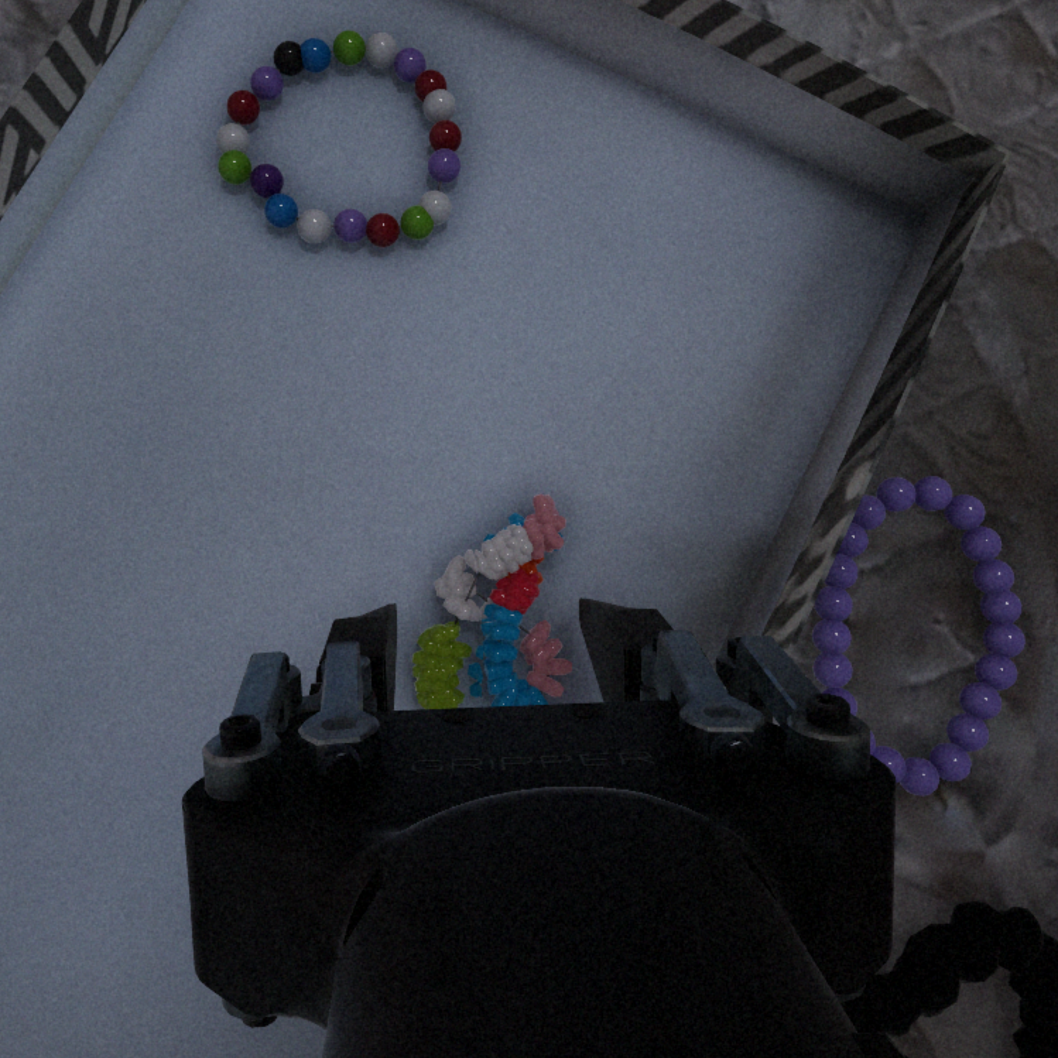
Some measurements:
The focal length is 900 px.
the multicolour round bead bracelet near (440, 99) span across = 7 cm
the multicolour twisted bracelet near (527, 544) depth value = 23 cm
